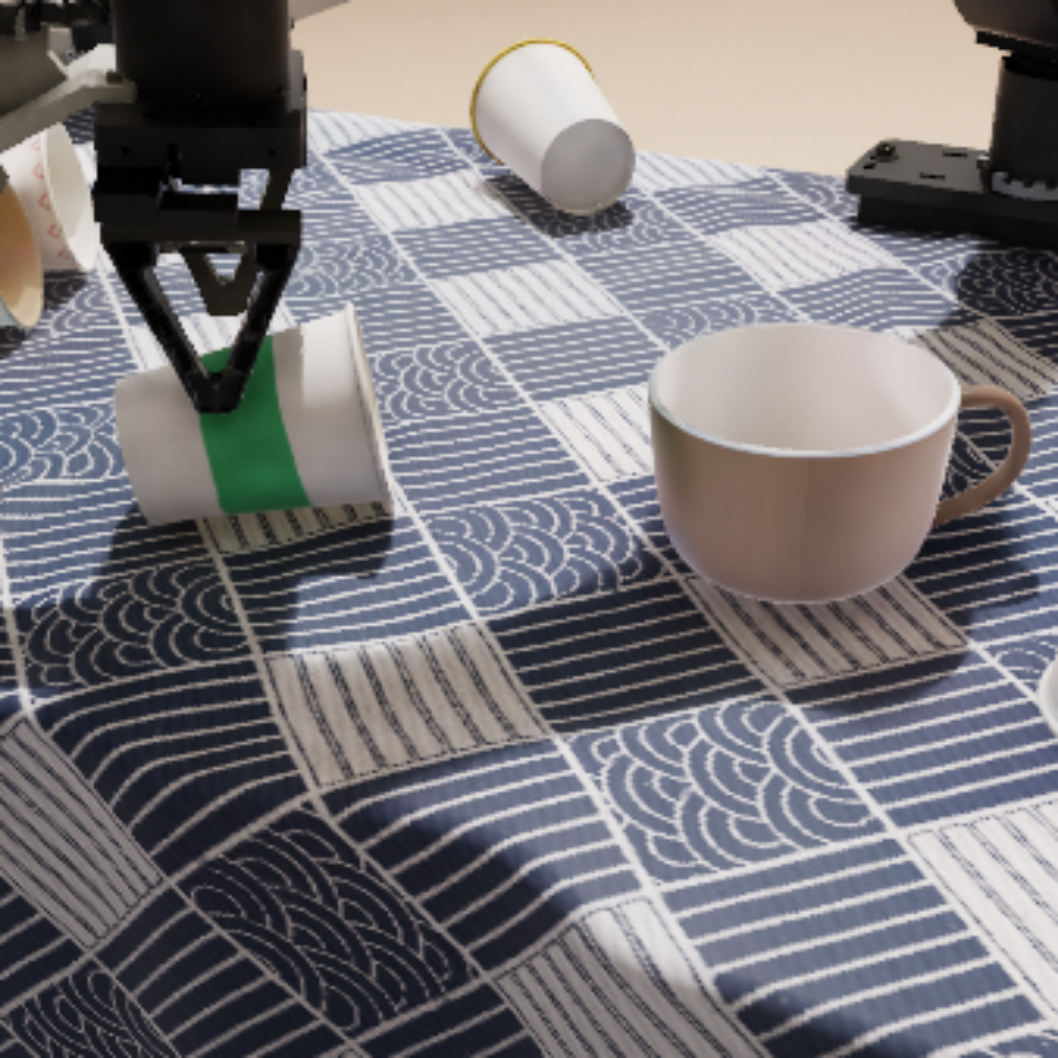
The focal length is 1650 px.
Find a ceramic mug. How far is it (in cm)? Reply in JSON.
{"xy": [737, 414], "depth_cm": 61.1}
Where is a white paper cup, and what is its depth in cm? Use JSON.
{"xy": [214, 471], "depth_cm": 59.6}
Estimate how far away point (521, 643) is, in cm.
55.6
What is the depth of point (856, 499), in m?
0.525
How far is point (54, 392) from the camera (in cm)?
72.9
